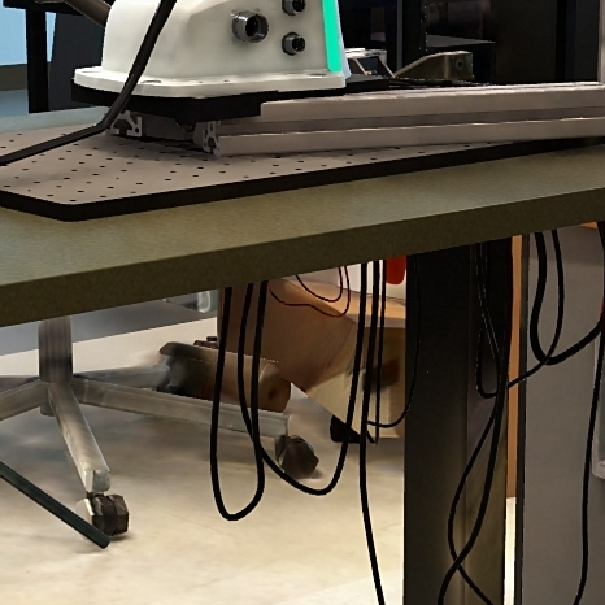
When you look at this photo, can you tell me which of the two, the point at (345,195) or the point at (334,377), is positioned farther away from the camera that took it?
A. the point at (334,377)
B. the point at (345,195)
A
Compute the depth of the point at (109,246) in camera coordinates.
A. 0.28 m
B. 0.13 m
C. 1.31 m
D. 0.60 m
C
depth from camera for the point at (361,146)
A. 1.62 m
B. 0.94 m
C. 4.79 m
D. 2.79 m
A
Quick one: depth of the point at (338,590)?
A. 1.26 m
B. 2.72 m
B
